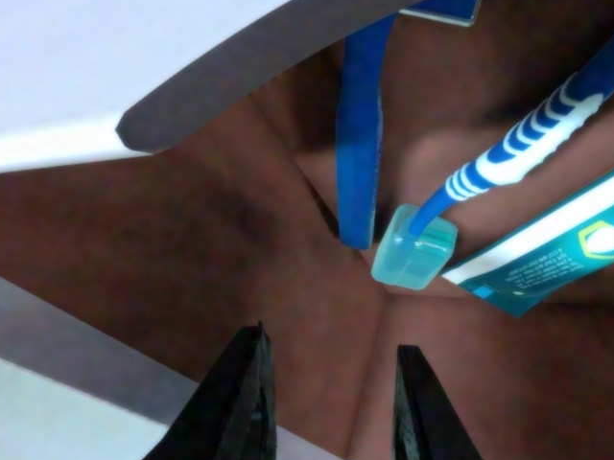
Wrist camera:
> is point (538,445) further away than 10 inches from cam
No
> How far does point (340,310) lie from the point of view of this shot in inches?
7.7 inches
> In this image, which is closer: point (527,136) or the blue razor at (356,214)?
Point (527,136)
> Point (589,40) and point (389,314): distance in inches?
6.0 inches
